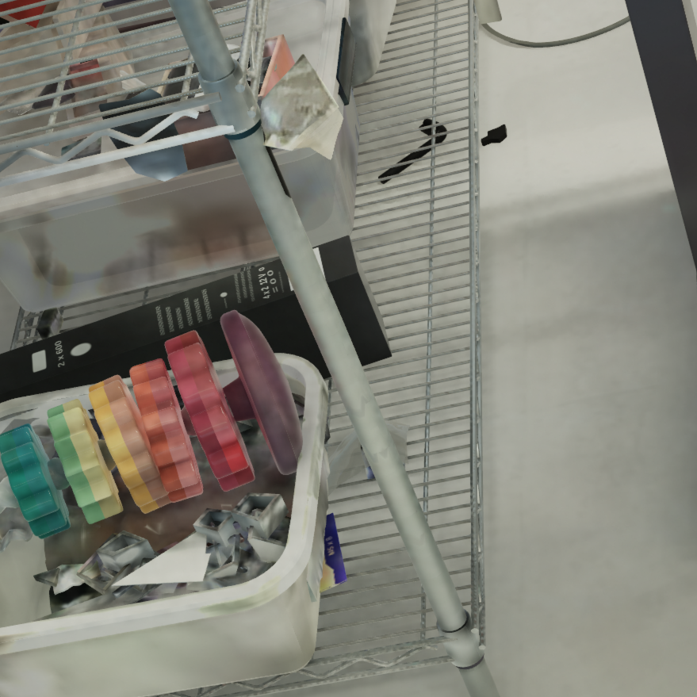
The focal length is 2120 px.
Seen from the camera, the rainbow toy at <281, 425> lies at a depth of one hundred eighty-two centimetres.
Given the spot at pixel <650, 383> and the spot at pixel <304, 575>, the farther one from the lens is the spot at pixel <650, 383>.
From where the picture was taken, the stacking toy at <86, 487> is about one hundred eighty-three centimetres away.
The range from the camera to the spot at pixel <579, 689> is one hundred ninety-one centimetres.
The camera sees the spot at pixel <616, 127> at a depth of two hundred fifty-three centimetres.
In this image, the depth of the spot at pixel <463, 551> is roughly two hundred nine centimetres.
